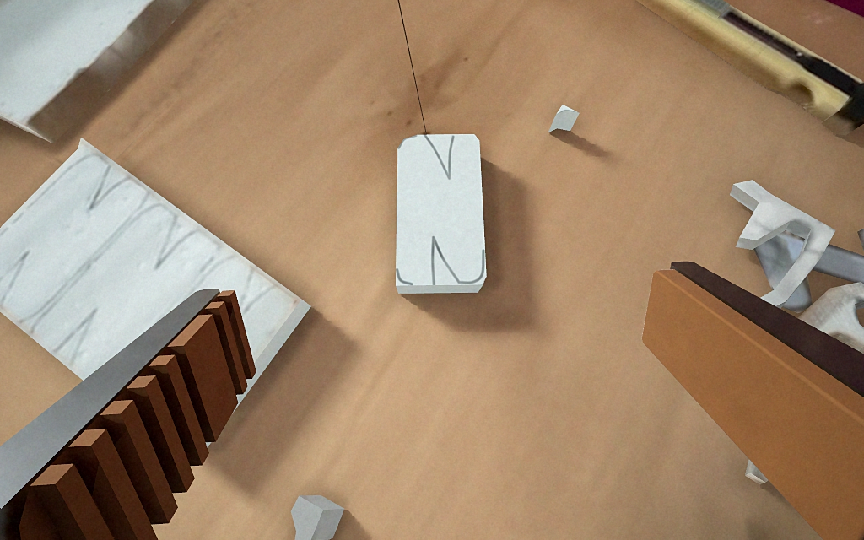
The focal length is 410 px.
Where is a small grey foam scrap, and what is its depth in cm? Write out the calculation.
Pixel: (323, 512)
Edges: (292, 517), (340, 517)
Apparent size = 340 - 292 = 48 px
Real size: about 1.6 cm
Distance from the camera = focal length * real size / apparent size = 410 * 1.6 / 48 = 13.7 cm
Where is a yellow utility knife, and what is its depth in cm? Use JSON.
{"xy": [744, 40], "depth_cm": 18.3}
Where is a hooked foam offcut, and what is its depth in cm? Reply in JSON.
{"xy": [787, 218], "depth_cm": 15.6}
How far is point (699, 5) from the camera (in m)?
0.19
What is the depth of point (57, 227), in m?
0.16
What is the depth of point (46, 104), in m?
0.17
